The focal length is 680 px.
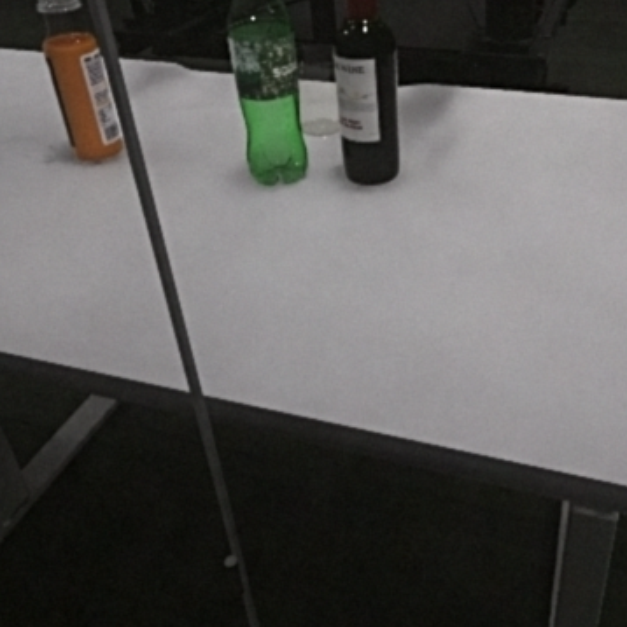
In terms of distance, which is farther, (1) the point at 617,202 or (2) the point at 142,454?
(2) the point at 142,454

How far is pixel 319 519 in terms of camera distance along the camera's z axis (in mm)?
1304

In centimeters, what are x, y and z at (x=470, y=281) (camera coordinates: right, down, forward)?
(13.1, -2.8, 55.5)

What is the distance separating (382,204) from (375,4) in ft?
0.63

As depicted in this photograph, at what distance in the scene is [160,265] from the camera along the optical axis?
1.388 feet

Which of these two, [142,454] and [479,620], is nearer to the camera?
[479,620]

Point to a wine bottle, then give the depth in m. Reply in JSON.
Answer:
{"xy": [361, 156], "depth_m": 0.671}

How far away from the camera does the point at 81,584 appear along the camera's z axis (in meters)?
1.29

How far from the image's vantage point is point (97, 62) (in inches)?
29.14

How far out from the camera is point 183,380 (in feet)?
1.67

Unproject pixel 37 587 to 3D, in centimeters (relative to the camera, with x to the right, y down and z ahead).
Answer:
(-42.7, 42.0, 129.4)

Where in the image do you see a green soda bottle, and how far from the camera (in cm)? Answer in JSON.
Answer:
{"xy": [263, 16], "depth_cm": 59.9}

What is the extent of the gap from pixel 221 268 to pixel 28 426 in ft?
3.64

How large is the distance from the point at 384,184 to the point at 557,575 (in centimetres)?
76.2

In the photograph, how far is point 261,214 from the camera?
673mm

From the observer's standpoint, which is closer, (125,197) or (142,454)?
(125,197)

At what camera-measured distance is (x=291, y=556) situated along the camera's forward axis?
4.135ft

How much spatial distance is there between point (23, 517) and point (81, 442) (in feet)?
0.50

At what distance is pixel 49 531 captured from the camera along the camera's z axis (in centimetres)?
137.2

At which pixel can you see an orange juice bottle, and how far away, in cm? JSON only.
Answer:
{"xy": [65, 67], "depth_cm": 72.6}
